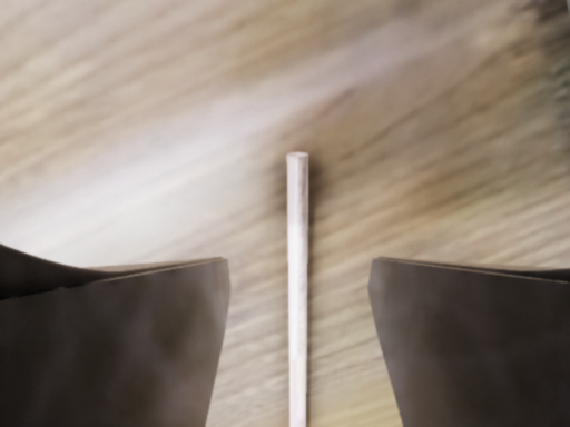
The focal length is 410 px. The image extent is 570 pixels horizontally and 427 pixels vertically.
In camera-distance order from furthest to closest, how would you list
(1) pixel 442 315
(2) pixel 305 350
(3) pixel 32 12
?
(2) pixel 305 350
(3) pixel 32 12
(1) pixel 442 315

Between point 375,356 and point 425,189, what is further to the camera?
point 375,356

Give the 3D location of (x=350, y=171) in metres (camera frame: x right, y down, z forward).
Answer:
(0.020, -0.013, 0.125)

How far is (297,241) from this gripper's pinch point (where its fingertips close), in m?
0.020

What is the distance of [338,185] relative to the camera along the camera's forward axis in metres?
0.126

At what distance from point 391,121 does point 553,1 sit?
5.0 cm

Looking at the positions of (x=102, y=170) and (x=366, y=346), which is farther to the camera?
(x=366, y=346)

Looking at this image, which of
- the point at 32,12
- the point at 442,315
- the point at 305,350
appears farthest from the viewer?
the point at 305,350

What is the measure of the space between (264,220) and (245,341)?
48 mm

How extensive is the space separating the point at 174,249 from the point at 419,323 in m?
0.088

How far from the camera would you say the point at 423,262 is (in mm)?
71

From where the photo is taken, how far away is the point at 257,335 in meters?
0.147

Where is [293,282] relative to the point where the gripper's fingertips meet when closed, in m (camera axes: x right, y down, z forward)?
(-0.001, 0.007, 0.025)

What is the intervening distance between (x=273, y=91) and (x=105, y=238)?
7.2 centimetres

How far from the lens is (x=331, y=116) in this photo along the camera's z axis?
0.389 feet

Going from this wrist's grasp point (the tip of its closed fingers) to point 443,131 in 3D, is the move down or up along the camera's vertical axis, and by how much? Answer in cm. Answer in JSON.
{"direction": "up", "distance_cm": 3.9}

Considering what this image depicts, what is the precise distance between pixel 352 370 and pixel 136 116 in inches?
4.57

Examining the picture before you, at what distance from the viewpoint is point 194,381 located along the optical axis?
0.072 m

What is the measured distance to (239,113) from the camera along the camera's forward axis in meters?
0.118

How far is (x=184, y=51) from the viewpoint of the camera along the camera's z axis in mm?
112

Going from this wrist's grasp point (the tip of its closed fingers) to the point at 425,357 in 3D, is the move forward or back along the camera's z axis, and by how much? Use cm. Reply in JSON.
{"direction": "back", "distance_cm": 3.9}

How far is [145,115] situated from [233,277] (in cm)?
5.9

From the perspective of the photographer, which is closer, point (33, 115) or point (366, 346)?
point (33, 115)

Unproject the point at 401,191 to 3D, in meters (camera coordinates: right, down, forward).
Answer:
(0.036, -0.007, 0.127)

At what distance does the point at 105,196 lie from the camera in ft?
0.420

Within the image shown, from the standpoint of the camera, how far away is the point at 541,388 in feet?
0.129

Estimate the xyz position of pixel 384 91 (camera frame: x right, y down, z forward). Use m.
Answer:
(0.028, -0.035, 0.116)
